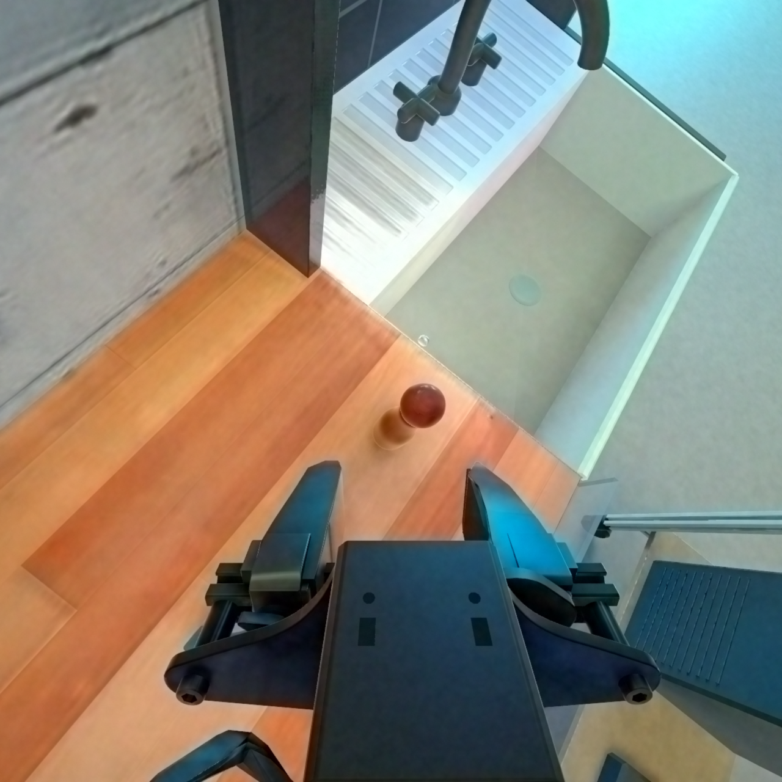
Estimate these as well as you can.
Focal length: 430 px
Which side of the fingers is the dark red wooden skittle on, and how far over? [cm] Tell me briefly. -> Maybe 0.9 centimetres right.
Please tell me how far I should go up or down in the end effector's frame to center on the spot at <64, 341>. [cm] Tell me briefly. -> Move the gripper 3.3 centimetres up.
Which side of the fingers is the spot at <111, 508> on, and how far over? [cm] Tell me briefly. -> Maybe 13.1 centimetres left.
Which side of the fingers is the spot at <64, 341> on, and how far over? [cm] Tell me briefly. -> Maybe 14.7 centimetres left.
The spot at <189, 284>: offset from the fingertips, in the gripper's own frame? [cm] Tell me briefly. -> Move 11.4 centimetres left, 4.6 centimetres up and 11.4 centimetres forward.
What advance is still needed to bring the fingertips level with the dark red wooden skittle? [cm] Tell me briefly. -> Looks like 2.8 centimetres.
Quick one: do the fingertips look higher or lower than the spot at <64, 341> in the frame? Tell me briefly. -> In the frame, the fingertips appear lower than the spot at <64, 341>.
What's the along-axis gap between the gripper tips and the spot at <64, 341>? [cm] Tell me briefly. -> The spot at <64, 341> is 5.9 centimetres ahead.
